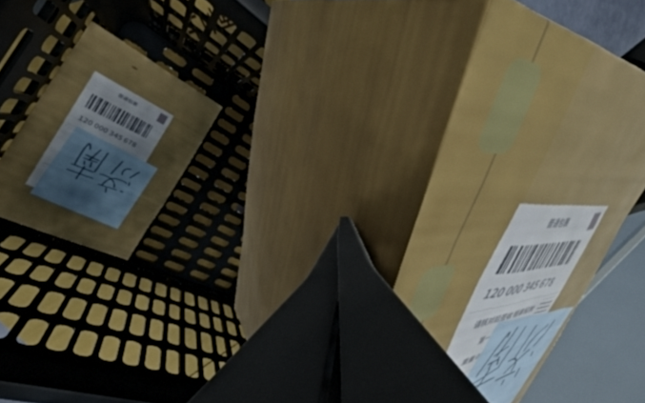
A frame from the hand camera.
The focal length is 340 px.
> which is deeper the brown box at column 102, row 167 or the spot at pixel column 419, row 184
The brown box at column 102, row 167.
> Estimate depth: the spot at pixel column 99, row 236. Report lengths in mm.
378 mm.
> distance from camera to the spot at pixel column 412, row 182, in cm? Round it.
8 cm.
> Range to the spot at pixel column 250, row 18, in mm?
266 mm.
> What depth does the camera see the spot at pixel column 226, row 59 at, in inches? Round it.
20 in.
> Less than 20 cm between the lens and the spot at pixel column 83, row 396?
No.
